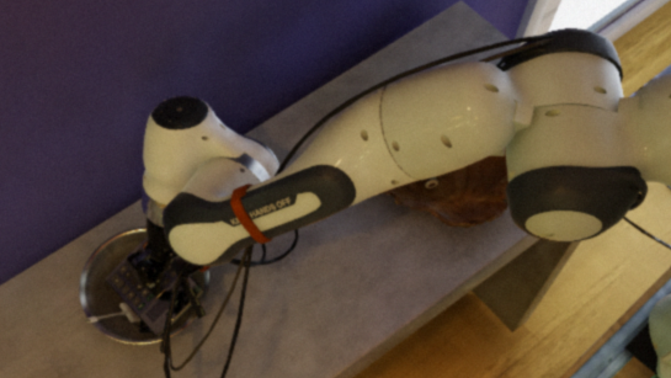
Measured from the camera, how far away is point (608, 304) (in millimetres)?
2167

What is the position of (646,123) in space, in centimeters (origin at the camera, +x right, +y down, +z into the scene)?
(28.0, -5.8, 79.8)

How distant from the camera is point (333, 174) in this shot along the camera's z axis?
84.9 cm

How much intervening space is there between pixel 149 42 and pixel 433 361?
4.007 feet

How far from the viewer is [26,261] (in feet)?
4.229

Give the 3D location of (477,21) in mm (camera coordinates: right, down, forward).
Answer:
(262, -315, 1628)

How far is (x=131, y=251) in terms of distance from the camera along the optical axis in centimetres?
128.2

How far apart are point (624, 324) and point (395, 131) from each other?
605 millimetres

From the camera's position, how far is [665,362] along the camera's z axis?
119.2cm

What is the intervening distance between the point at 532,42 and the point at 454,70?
0.102 m

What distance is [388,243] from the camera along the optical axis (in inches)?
53.56

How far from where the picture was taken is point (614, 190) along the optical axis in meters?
0.784

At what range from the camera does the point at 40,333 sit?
1235 mm

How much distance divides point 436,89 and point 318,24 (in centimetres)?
65.5

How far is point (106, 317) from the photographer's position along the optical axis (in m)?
1.195

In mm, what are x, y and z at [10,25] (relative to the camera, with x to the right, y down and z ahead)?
(-385, -194, 941)

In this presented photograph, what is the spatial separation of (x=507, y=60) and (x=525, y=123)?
86 mm
